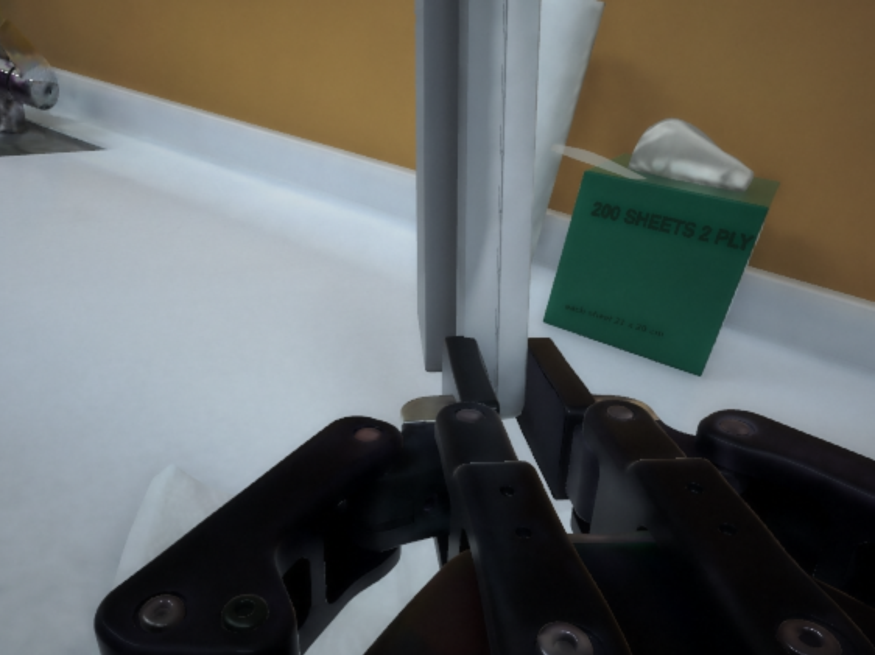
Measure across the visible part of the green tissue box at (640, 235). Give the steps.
Real size ≈ 15.6 cm
Endpoints: (603, 343), (681, 119)
Size in the image = √((681 − 603)² + (343 − 119)²) = 237 px
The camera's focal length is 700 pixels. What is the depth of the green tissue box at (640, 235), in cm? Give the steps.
Depth = focal length × real size / size in the image = 700 × 15.6 / 237 = 46.1 cm
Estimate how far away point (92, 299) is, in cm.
43.6
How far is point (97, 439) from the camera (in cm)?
30.8
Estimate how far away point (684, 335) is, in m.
0.470
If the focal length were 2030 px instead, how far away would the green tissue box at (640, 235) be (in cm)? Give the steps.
Depth = focal length × real size / size in the image = 2030 × 15.6 / 237 = 133.6 cm
